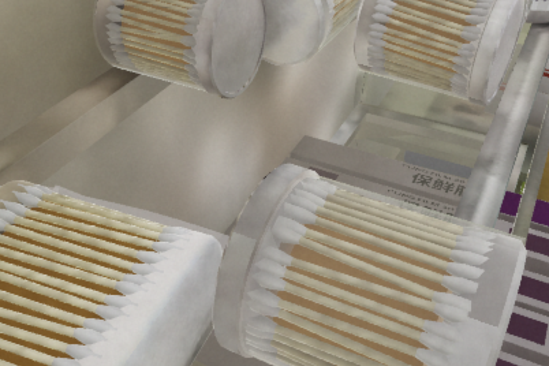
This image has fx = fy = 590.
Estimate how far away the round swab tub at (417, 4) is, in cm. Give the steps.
True size ≈ 8.4 cm
Edge pixels: (360, 5), (514, 49)
Apparent size = √((514 - 360)² + (49 - 5)²) = 160 px
Distance = focal length × true size / apparent size = 590 × 8.4 / 160 = 31.0 cm
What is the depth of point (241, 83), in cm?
31.5
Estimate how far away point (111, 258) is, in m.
0.170
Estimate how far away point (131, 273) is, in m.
0.169
